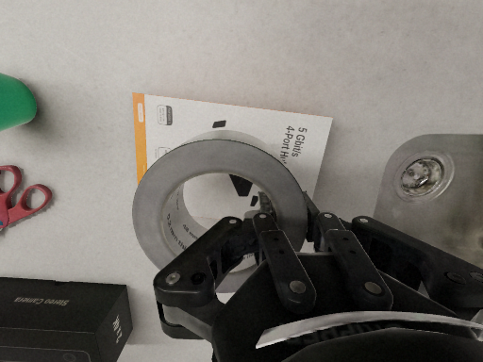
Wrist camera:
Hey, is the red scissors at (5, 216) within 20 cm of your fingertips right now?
no
